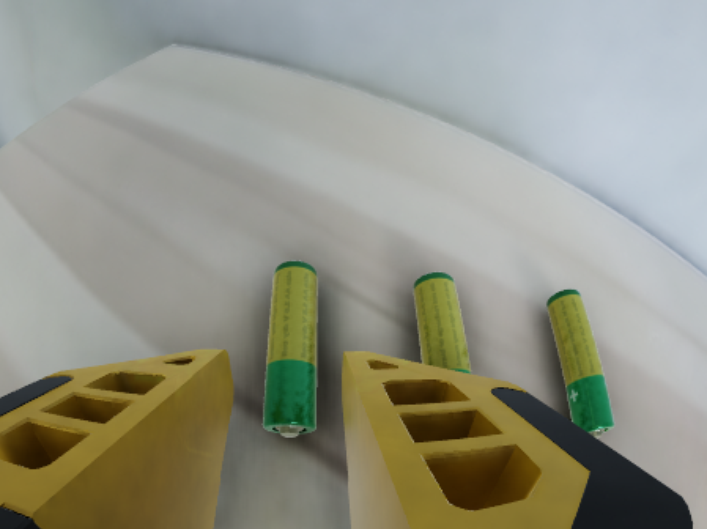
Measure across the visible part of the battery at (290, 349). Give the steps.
Physical size ≈ 1.3 cm
Opposite edges: (267, 349), (316, 349)
Size in pixels = 316 − 267 = 49 px
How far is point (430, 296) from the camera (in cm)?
10.8
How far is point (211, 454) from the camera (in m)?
0.068
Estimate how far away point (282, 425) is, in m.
0.087
